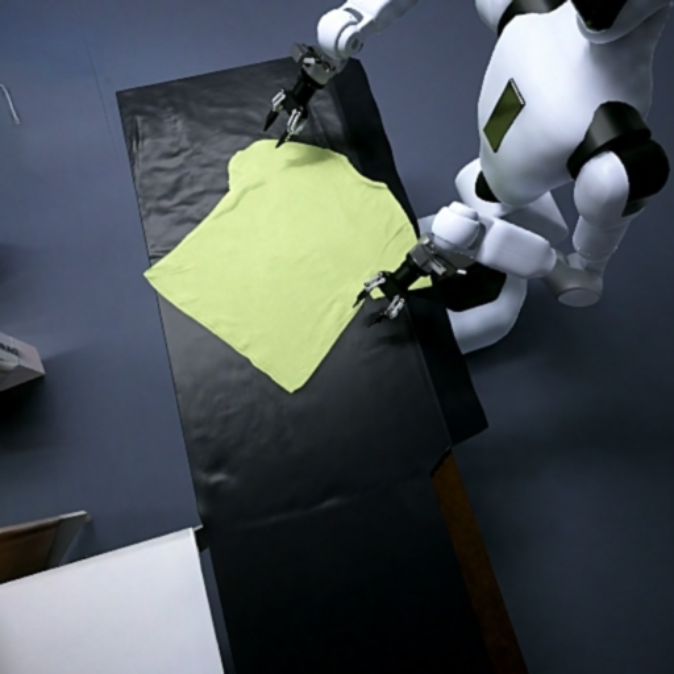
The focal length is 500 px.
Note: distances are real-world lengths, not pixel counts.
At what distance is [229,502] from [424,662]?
1.735 ft

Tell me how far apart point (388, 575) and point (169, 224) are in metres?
0.988

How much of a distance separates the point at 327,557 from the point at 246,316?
0.580 m

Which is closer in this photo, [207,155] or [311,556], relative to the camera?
[311,556]

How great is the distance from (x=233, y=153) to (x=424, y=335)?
703 mm

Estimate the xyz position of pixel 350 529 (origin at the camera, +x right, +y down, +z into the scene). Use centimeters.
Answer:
(3.1, 42.6, 111.0)

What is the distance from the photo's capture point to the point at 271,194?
132.0cm

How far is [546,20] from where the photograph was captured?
0.881m

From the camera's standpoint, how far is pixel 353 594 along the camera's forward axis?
1074 millimetres

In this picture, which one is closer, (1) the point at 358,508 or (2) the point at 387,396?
(1) the point at 358,508

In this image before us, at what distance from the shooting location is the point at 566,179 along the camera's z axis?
3.232 feet

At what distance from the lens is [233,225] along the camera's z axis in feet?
4.224

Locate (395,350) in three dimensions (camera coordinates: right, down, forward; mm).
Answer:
(144, 34, 1230)

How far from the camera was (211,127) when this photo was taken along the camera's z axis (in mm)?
1366

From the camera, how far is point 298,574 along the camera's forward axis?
1077 mm

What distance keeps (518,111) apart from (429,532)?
0.879 m

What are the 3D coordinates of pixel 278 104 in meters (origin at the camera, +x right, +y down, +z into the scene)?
(-0.147, -0.582, 1.257)

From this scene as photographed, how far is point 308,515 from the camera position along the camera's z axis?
43.76 inches

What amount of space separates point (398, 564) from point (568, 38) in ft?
3.503

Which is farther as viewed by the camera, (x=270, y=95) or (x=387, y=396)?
(x=270, y=95)

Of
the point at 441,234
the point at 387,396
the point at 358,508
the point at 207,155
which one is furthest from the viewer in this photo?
the point at 207,155

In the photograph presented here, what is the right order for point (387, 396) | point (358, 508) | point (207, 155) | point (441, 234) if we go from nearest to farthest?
point (441, 234)
point (358, 508)
point (387, 396)
point (207, 155)

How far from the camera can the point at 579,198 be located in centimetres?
90.7
